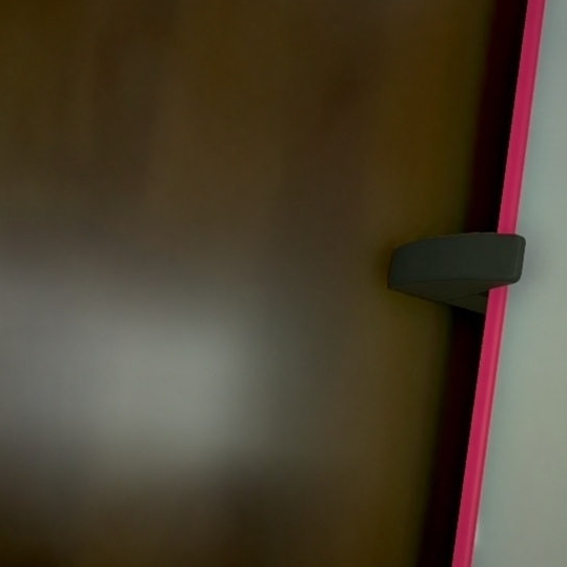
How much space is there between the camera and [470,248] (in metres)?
0.18

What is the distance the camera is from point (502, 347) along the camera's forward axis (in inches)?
7.41

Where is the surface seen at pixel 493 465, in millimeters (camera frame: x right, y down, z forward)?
(56, 48, 181)

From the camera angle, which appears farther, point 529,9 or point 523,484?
point 529,9

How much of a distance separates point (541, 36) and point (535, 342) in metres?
0.09

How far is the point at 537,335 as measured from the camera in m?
0.18

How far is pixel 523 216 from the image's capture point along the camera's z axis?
0.20m

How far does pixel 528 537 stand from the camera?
173 millimetres

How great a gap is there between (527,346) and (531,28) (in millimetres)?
96

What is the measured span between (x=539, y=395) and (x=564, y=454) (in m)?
0.02

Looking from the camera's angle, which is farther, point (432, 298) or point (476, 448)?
point (432, 298)

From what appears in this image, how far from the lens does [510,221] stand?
194mm

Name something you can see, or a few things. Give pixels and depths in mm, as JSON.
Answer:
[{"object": "dark grey whiteboard stand", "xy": [473, 255], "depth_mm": 183}]

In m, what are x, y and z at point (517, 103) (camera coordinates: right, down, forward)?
(0.069, -0.053, 0.202)

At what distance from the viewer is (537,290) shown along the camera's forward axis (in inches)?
7.41

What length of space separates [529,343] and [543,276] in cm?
1.9

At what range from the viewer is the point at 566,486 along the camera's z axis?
0.17 meters
